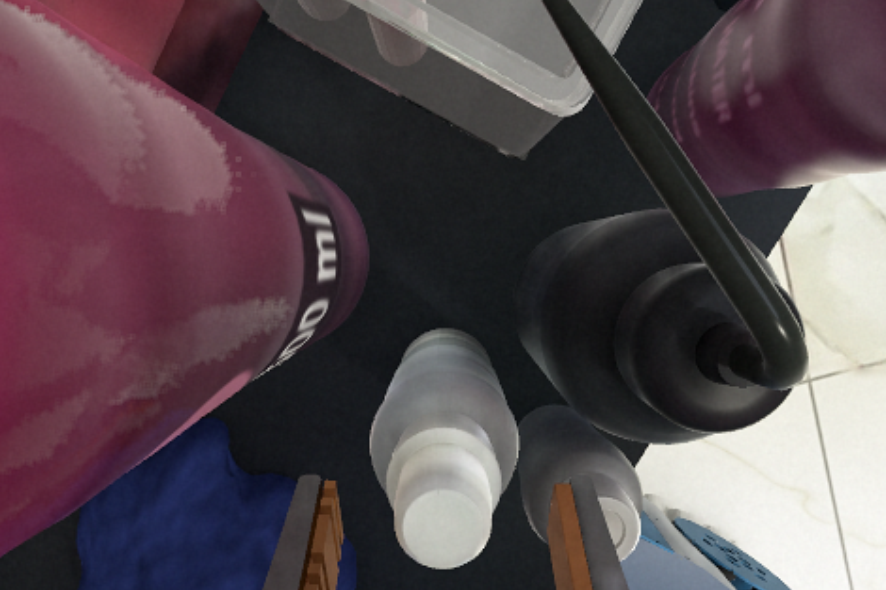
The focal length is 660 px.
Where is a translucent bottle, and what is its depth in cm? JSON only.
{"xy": [442, 359], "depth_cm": 17.2}
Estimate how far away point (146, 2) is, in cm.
18.0
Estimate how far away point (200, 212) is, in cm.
7.7
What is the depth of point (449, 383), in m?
0.146
